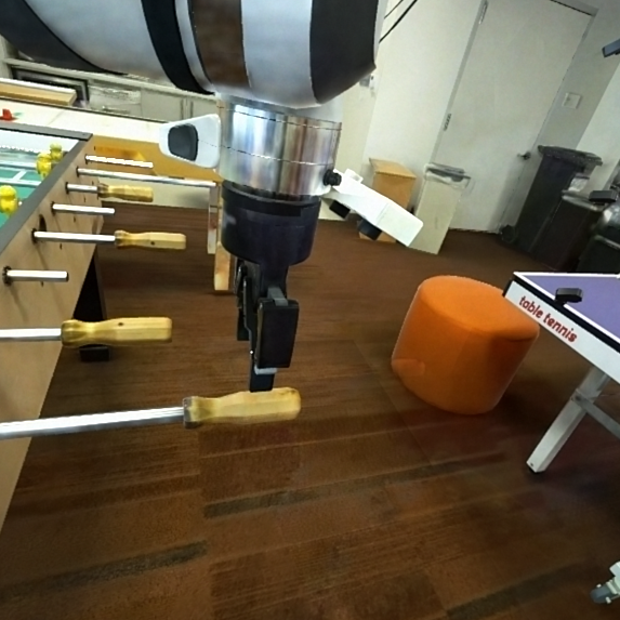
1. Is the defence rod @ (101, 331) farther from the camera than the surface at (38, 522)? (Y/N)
N.
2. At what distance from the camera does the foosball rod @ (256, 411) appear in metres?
0.400
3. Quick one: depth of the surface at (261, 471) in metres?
1.260
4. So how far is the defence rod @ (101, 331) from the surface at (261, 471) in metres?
0.955
